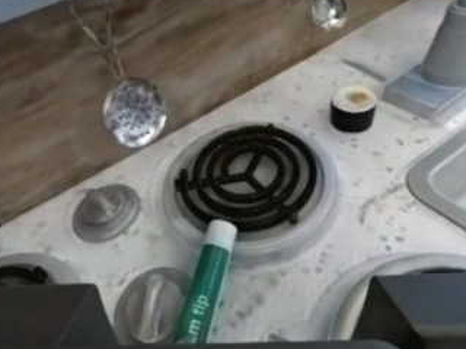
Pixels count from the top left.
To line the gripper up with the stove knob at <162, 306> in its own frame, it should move 37mm left and 20mm down.
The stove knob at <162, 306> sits 59mm from the gripper's fingertips.
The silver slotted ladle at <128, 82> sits 171mm from the gripper's fingertips.
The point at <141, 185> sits 159mm from the gripper's fingertips.
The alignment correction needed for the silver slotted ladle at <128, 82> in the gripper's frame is 69mm left and 96mm up.
